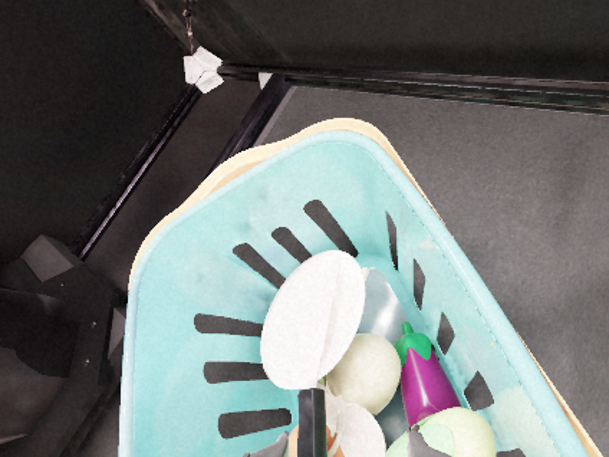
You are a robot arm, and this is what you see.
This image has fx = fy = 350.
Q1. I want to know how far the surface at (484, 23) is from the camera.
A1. The surface at (484, 23) sits about 0.263m away.

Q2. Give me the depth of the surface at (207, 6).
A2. About 0.428m.

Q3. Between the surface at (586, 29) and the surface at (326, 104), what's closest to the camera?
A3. That would be the surface at (586, 29).

